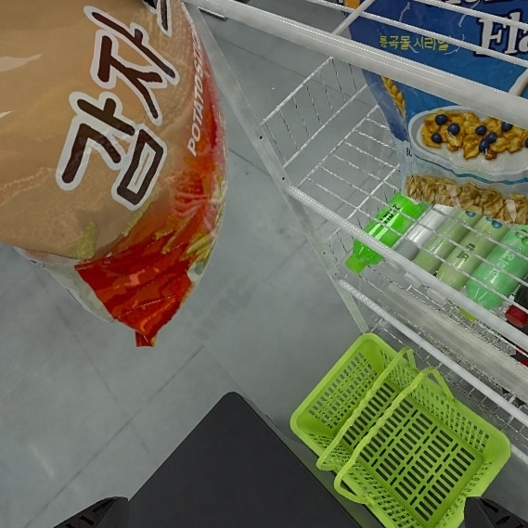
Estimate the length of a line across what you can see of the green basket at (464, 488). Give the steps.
True span ~ 25.4 cm
Edges: (350, 499), (447, 386)
Span in pixels = sqrt((447 - 350)**2 + (499 - 386)**2) = 149 px
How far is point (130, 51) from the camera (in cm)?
14.4
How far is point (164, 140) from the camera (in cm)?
15.2
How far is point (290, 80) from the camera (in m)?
1.73
